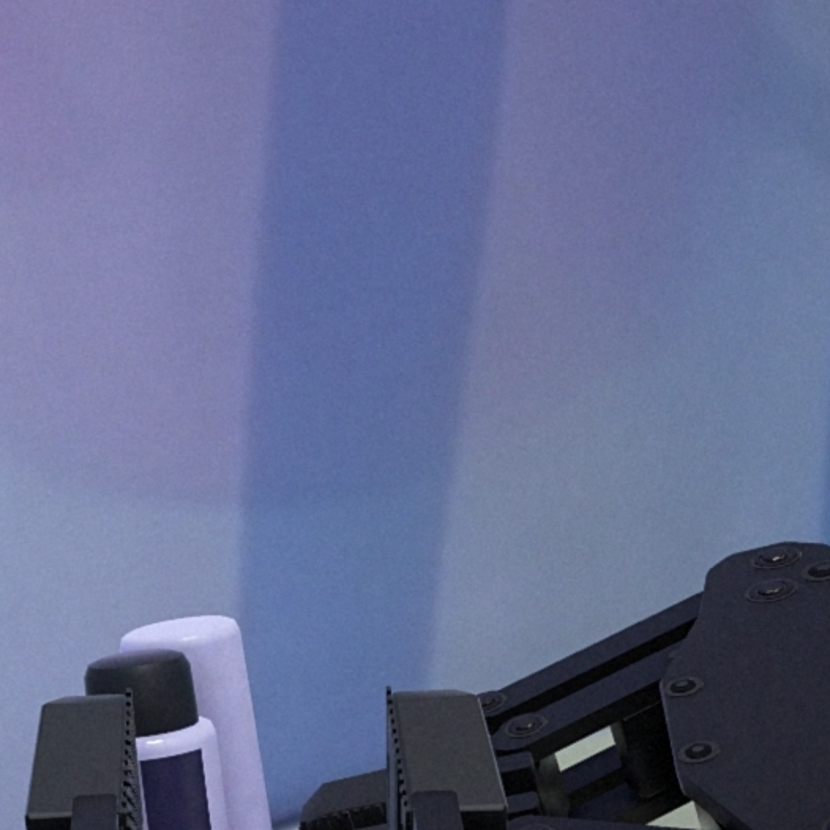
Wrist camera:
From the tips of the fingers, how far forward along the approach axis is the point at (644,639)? Approximately 5.7 centimeters
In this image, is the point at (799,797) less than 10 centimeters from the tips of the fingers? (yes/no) Yes
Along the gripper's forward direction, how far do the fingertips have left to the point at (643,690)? Approximately 4.4 centimeters
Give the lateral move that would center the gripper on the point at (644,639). Right: 5.5 centimeters
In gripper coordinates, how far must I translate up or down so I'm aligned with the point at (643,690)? Down: 2.9 centimeters
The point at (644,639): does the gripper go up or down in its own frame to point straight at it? Down
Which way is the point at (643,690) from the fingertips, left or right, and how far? Right: 5.1 centimeters
